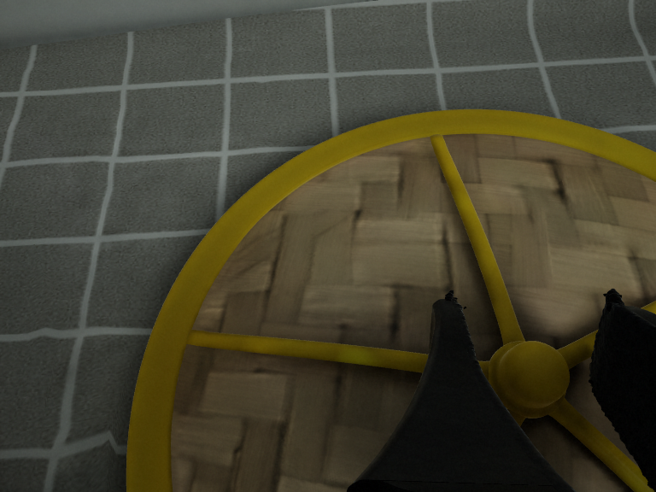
### farther from camera: point (130, 466) than point (66, 40)? Format: JSON
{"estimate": false}

### Please tell me the depth of point (648, 398) as seen from the camera. (Unit: meters) Format: JSON
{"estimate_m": 0.10}

### What's the range from the camera to point (325, 453)? (Unit: meters) Format: JSON
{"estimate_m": 0.12}

### I'd like the distance from the camera to point (93, 407). (Unit: meters) Format: JSON
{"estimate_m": 0.16}

